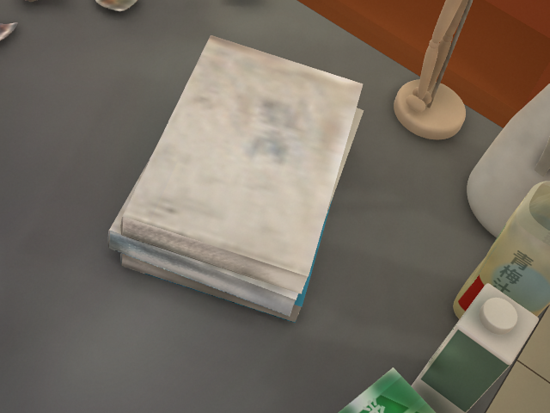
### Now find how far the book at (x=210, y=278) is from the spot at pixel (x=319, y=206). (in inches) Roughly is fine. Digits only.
4

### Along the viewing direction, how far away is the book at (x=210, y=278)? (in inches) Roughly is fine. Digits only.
27

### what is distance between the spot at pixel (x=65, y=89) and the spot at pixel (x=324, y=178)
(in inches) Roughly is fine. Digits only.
12

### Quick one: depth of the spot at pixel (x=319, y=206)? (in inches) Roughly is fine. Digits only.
27

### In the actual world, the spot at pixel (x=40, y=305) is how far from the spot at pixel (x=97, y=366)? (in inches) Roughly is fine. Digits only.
3

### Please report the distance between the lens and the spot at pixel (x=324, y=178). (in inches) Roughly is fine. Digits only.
28

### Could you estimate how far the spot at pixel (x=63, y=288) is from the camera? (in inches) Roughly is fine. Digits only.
27

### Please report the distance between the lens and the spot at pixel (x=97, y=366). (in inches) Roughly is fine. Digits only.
26

